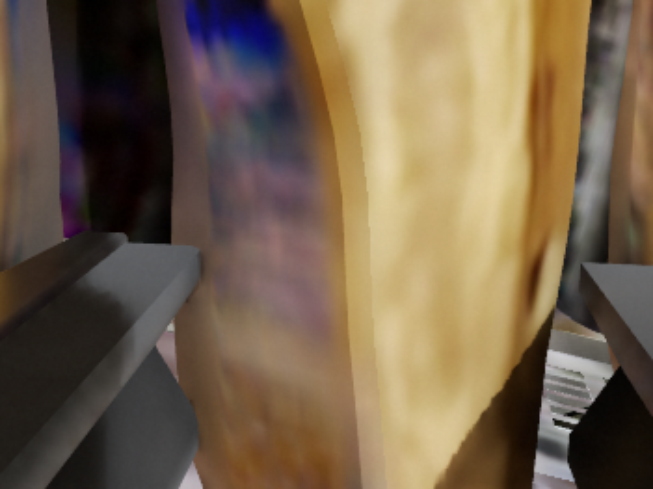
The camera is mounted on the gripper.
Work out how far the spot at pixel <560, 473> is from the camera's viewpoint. 187 mm.
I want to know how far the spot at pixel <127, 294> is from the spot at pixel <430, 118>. 28 mm.
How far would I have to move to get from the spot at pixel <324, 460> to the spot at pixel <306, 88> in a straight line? 31 mm.
